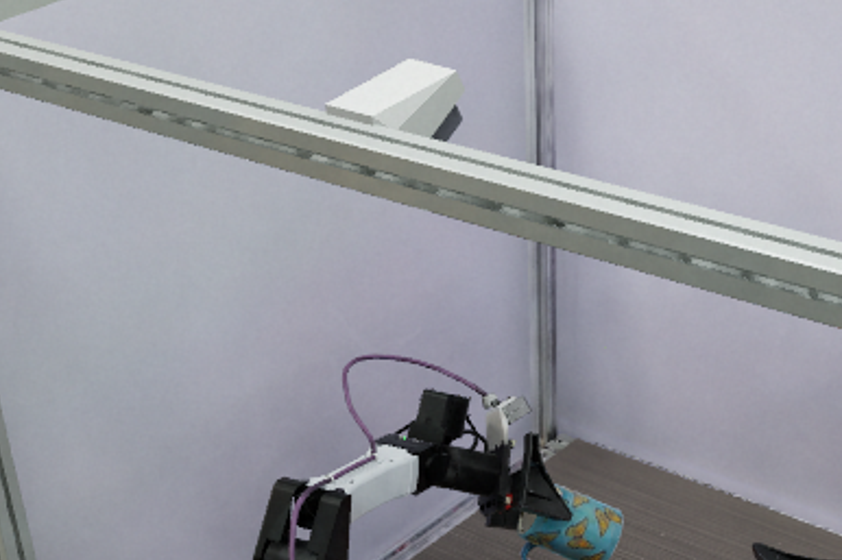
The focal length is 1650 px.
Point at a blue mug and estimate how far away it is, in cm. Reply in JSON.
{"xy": [600, 524], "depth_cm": 214.8}
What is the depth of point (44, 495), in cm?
201.2
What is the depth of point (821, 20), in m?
2.147
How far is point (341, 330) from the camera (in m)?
2.344
